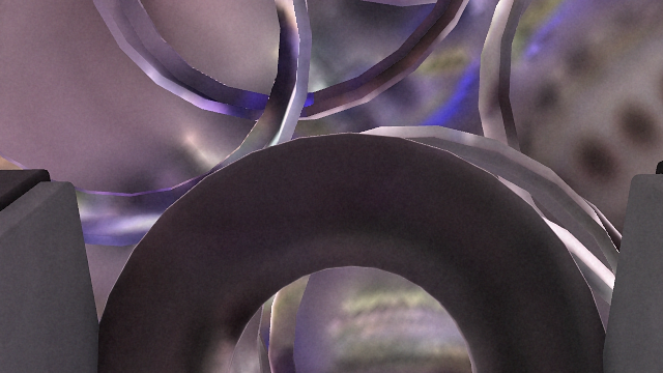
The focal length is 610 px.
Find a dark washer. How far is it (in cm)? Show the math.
Position in the image: (200, 240)
Opposite edges: (131, 252), (569, 252)
Span in pixels = 569 - 131 = 438 px
Actual span ≈ 4.9 cm
Distance = focal length × actual span / span in pixels = 610 × 4.9 / 438 = 6.8 cm
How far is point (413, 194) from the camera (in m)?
0.069
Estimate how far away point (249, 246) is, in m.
0.068
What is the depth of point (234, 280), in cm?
6.7
